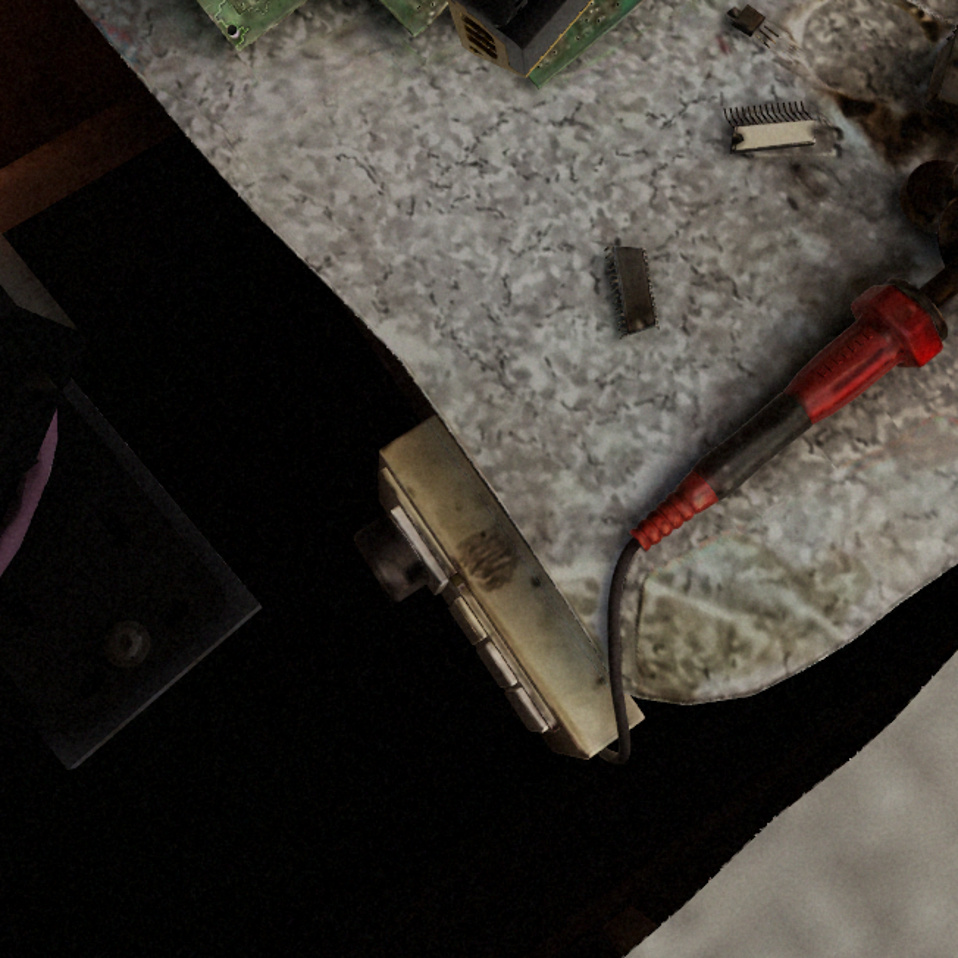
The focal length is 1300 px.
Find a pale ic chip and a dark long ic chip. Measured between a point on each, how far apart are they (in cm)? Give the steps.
Pale ic chip: pixel (769, 138), depth ≈ 48.1 cm
Dark long ic chip: pixel (634, 301), depth ≈ 46.2 cm
Gap across the image ≈ 8.2 cm
Depth gap = 48.1 − 46.2 = 1.9 cm
Straight-line distance = √(gap across the image² + depth gap²) = √(8.2² + 1.9²) = 8.4 cm
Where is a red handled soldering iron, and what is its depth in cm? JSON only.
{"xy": [826, 381], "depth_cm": 43.8}
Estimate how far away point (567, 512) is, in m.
0.448
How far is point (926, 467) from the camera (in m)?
0.454
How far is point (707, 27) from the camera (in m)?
0.498
